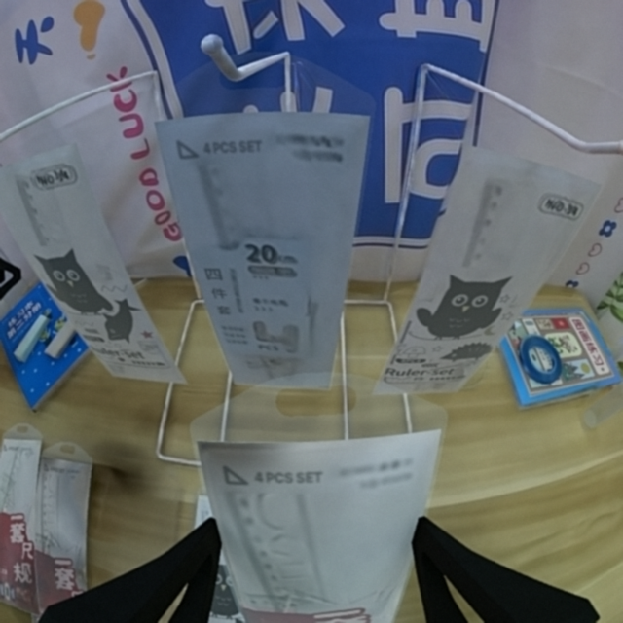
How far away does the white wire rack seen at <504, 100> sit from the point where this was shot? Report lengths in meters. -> Relative to the camera, the white wire rack seen at <504, 100> sits at a depth of 0.111 m.
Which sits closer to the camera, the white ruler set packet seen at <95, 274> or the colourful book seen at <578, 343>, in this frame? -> When the white ruler set packet seen at <95, 274> and the colourful book seen at <578, 343> are compared by distance to the camera, the closer is the white ruler set packet.
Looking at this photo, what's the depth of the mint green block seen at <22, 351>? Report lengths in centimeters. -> From where the picture was taken, the mint green block seen at <22, 351> is about 31.7 cm away.
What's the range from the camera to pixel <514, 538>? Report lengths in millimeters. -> From the lens, pixel <514, 538> is about 216 mm away.
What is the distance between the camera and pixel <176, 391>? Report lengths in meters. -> Pixel <176, 391> appears at a camera distance of 0.321 m.
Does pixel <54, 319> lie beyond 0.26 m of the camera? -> yes
